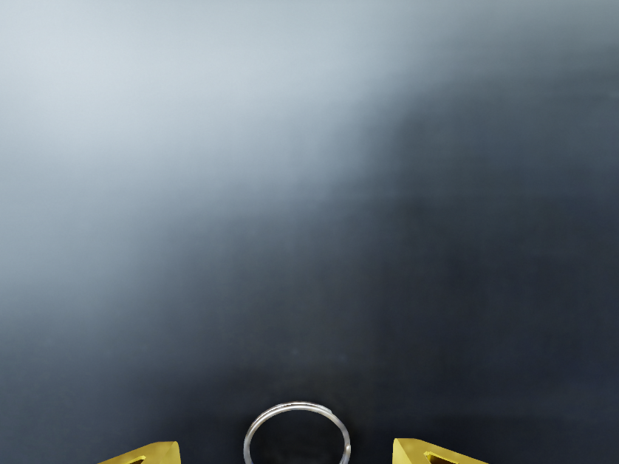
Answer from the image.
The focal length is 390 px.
How far must the end effector travel sideways and vertically to aim directly at the spot at <590, 217>? Reply in plain English. Approximately 0.070 m to the right and 0.051 m up.
Robot, how far are your fingertips from the silver split ring? Reply in plain English. 0.013 m in a straight line.
How far should the end effector advance along its axis to be level with the spot at <590, 217>? Reply in plain English. Around 0.018 m to go.
How big is the sideways gap from the hand to the spot at <263, 328>, and which way? Reply in plain English. Should be 0.006 m to the left.
